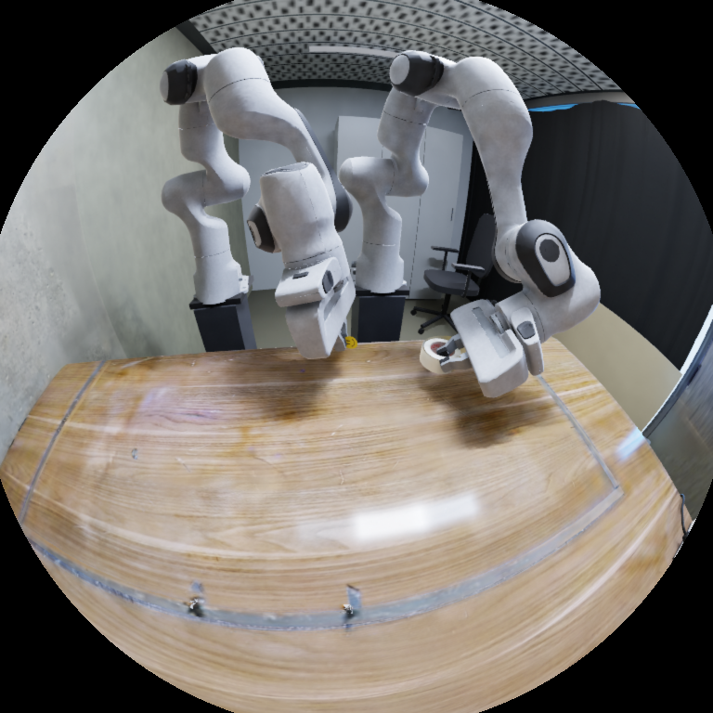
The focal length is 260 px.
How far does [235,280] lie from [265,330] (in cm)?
161.2

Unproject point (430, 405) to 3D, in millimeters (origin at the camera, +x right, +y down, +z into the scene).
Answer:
(120, 79, 405)

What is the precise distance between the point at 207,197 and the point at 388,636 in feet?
2.88

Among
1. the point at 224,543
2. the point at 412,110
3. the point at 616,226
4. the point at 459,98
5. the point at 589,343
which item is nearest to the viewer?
the point at 224,543

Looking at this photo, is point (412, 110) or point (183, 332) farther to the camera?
point (183, 332)

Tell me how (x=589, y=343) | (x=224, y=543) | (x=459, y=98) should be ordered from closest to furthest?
(x=224, y=543) < (x=459, y=98) < (x=589, y=343)

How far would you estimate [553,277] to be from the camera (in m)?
0.27

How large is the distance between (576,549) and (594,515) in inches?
2.78

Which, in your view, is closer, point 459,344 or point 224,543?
point 224,543

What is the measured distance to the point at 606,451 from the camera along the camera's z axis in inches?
11.68

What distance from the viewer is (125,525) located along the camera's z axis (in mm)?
189

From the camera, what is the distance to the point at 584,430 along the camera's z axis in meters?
0.34

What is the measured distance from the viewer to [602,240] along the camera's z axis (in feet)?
3.44

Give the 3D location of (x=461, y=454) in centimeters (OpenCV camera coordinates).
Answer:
(14.9, 13.8, 32.8)

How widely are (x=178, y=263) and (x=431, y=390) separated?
149.5 cm

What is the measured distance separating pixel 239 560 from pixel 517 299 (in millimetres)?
489

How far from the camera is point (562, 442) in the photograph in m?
0.33

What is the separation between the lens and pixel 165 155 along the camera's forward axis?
0.81m

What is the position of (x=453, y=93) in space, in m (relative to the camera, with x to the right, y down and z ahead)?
(0.163, -0.443, 0.252)

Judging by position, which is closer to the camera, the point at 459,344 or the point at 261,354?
the point at 459,344

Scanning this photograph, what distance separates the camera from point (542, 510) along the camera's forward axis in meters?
0.24

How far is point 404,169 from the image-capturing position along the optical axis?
1.740ft

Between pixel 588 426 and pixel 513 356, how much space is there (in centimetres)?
29.3
